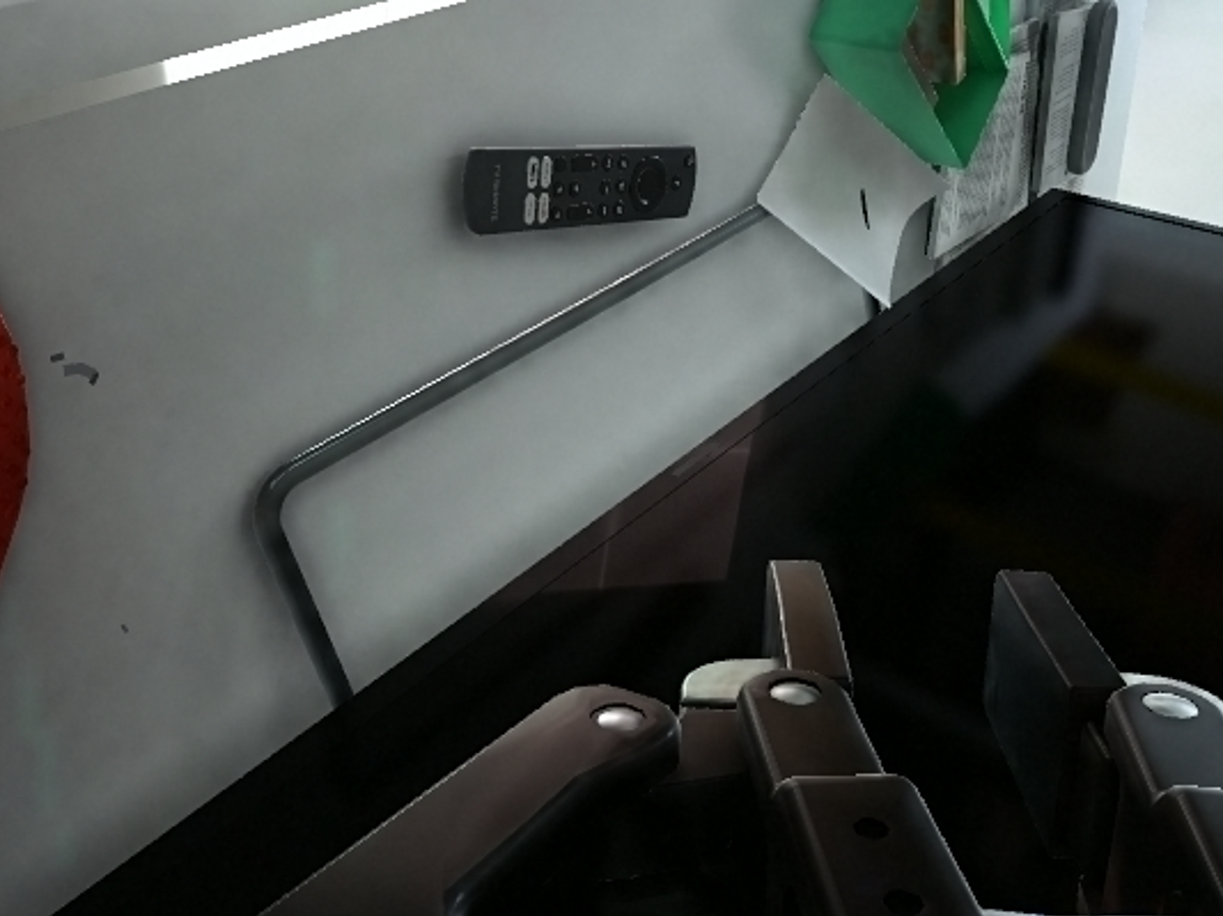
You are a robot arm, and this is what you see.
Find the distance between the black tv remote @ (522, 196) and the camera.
540 mm.
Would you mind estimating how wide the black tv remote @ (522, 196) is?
38 mm.
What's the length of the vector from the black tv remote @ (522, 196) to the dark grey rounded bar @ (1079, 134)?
616 mm.
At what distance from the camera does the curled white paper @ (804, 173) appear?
733 mm.
